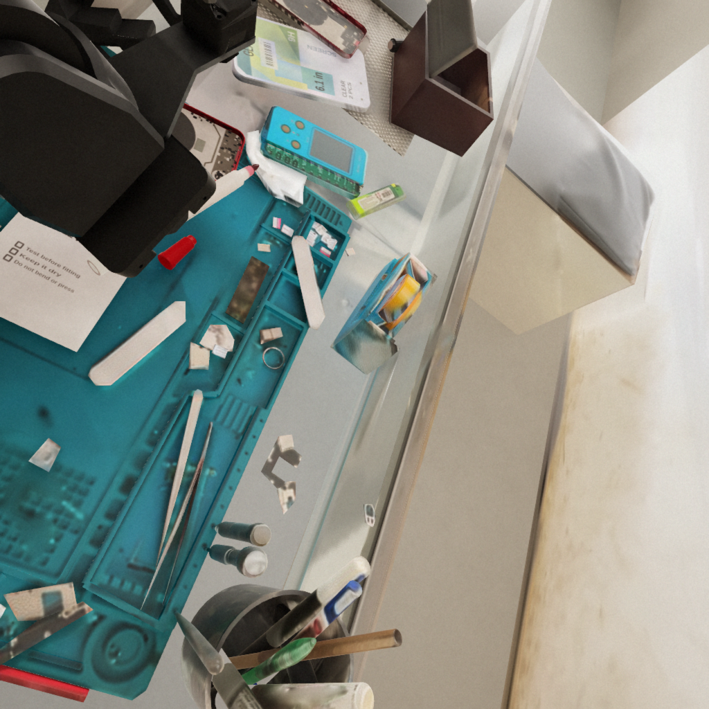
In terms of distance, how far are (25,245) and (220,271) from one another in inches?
5.89

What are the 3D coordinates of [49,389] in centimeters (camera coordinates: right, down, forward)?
(-22.4, 2.6, 36.0)

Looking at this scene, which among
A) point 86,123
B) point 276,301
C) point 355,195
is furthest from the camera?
point 355,195

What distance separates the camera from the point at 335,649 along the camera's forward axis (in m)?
0.29

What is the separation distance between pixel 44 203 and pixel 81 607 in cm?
27.8

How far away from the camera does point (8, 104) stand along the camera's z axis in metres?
0.14

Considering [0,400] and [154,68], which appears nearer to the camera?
[154,68]

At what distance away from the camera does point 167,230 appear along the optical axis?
0.23 m

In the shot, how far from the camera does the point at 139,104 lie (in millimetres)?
226

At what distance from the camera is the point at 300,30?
580mm

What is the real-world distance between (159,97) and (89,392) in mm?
235

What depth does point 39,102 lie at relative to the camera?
5.79 inches

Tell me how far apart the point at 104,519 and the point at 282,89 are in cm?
46.4

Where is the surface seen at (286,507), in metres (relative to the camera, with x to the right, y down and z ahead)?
(-0.058, 0.130, 0.415)

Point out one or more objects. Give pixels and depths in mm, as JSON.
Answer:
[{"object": "small metal brackets", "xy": [286, 491], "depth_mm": 420}, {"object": "dark brown strip", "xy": [239, 304], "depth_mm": 447}, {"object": "blue tape dispenser", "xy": [394, 300], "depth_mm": 460}, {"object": "lime-green box", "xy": [387, 196], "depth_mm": 568}, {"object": "brown box", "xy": [443, 55], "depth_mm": 554}, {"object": "brown wooden rod", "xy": [339, 645], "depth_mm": 288}]

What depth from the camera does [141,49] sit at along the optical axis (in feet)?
0.74

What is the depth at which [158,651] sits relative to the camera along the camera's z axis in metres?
0.34

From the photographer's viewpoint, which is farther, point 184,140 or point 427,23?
point 427,23
